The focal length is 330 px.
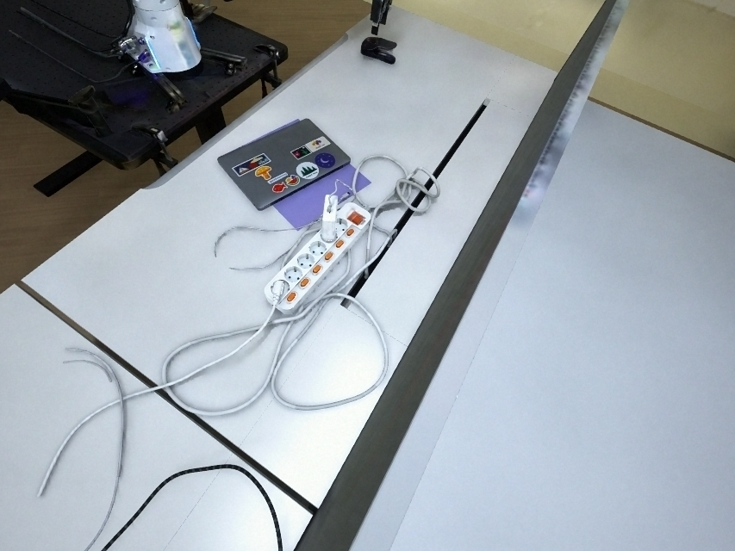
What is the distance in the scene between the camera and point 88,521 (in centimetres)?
49.7

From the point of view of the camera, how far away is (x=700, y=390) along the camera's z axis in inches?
29.68

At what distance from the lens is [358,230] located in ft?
2.550

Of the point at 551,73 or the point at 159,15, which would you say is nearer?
the point at 159,15

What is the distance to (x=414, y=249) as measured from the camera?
2.711 ft

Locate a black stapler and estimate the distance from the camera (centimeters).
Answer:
[370, 51], 117.3 centimeters

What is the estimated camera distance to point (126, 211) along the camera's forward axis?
76.5 cm

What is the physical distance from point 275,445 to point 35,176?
6.650 ft

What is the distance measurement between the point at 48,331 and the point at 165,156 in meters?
0.529

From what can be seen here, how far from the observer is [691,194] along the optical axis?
1.057 metres

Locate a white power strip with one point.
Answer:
[355, 219]

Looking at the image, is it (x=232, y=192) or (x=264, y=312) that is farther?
(x=232, y=192)

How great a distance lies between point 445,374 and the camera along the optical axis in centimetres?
28.3

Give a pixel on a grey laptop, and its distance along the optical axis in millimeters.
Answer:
(301, 164), 887 millimeters

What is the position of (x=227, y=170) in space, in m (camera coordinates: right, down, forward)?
(-0.370, -0.278, 0.847)

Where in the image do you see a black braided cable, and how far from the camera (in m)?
[207,469], 0.531 m

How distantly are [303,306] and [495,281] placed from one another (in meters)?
0.462

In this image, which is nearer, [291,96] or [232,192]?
[232,192]

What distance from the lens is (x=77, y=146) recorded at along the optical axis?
1.722 meters

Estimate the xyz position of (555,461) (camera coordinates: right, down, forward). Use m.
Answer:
(0.354, 0.353, 0.643)

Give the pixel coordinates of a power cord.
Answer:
[178, 402]

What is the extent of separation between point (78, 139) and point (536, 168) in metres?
1.058
